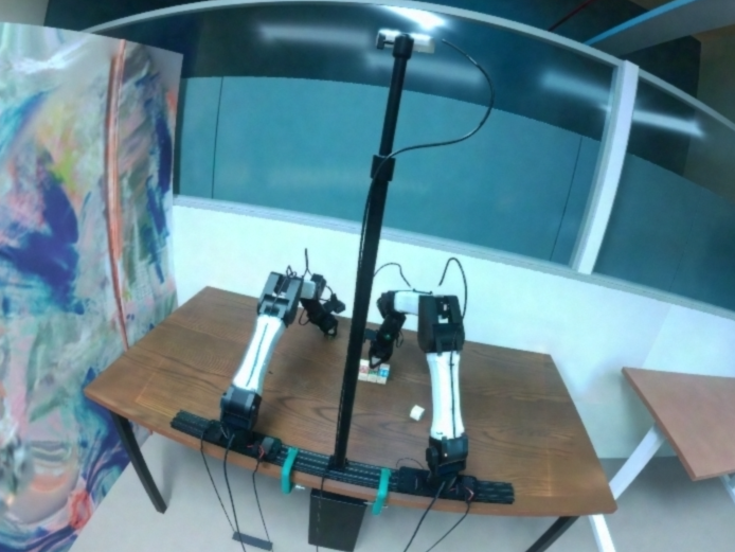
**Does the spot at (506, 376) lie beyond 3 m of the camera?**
No

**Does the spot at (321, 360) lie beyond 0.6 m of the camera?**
Yes

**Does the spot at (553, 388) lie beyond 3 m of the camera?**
No

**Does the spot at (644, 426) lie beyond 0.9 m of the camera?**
Yes

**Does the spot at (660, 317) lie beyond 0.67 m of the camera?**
Yes

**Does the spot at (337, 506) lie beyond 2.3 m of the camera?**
No

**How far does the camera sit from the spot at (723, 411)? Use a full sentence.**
The depth of the spot at (723, 411) is 1.033 m.

